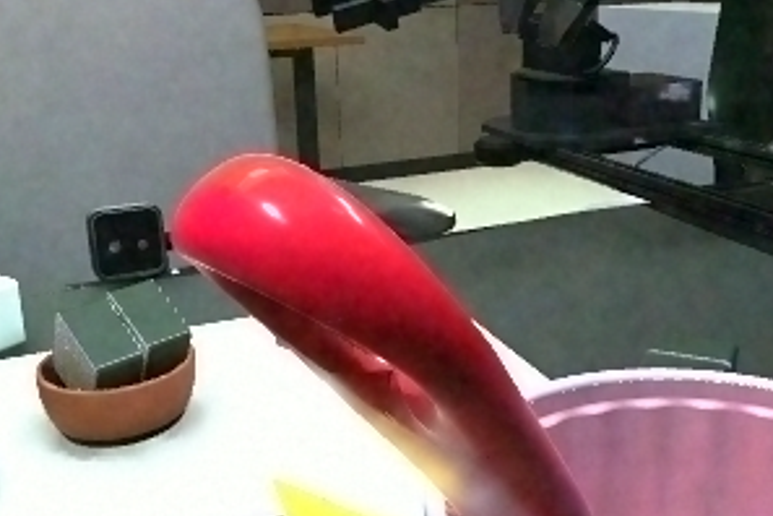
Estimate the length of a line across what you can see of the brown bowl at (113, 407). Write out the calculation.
True size ≈ 6.0 cm
Edges: (41, 403), (192, 391)
Apparent size = √((192 − 41)² + (403 − 391)²) = 151 px
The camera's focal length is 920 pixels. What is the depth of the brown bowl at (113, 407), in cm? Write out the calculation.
Depth = focal length × true size / apparent size = 920 × 6.0 / 151 = 36.6 cm
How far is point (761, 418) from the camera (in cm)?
19.1
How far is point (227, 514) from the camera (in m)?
0.272
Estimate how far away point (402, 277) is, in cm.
5.1
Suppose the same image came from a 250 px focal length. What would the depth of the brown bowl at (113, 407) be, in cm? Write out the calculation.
Depth = focal length × true size / apparent size = 250 × 6.0 / 151 = 9.9 cm
